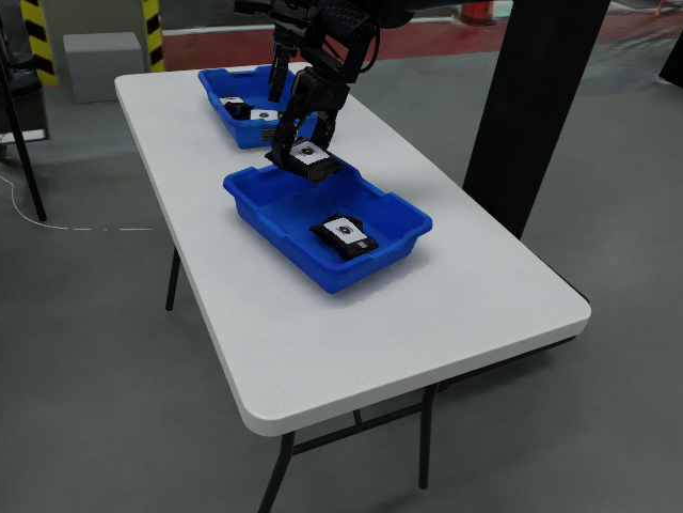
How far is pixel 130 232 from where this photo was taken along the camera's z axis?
2.15 m

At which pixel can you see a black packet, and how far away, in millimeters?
(316, 161), 911 millimeters

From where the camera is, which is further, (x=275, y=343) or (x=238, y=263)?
(x=238, y=263)

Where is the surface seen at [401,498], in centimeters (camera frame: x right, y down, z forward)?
(15.6, 62.8, 141.8)

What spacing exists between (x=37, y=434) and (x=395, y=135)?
48.59 inches

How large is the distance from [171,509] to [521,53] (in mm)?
1401

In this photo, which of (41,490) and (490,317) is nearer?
(490,317)

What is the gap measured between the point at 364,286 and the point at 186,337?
1050 millimetres

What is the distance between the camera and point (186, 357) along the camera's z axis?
1.70 meters

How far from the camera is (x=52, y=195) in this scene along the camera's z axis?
229.7 cm

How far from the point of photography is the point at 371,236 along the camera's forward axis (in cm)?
95.6

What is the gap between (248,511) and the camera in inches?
52.90

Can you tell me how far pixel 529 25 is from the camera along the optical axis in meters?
1.29

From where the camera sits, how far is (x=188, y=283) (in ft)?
6.43

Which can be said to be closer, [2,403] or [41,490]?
[41,490]

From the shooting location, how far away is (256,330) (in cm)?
78.8

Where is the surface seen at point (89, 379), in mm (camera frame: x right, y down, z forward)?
(-752, 368, 1589)

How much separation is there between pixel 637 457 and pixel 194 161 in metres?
1.47
